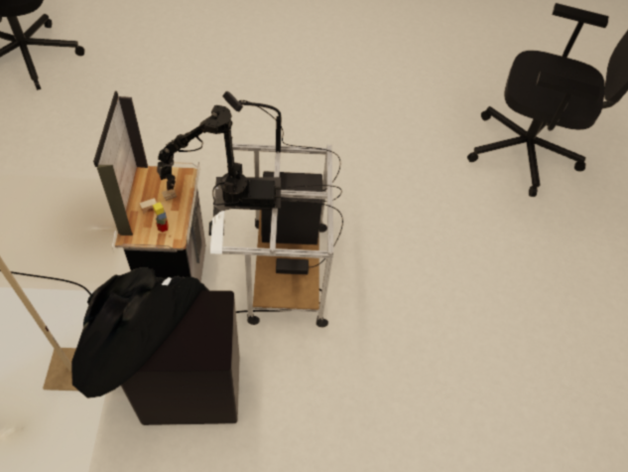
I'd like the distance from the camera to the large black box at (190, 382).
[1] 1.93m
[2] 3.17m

[1]

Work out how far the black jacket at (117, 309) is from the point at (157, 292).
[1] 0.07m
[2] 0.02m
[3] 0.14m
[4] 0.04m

[3]

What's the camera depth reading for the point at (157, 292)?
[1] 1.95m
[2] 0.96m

[1]

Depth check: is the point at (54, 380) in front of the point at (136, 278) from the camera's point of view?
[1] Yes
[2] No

[2]

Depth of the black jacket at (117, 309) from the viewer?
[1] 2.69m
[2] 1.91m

[2]

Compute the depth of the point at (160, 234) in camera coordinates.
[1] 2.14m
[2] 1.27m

[1]

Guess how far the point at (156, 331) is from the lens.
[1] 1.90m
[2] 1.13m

[1]

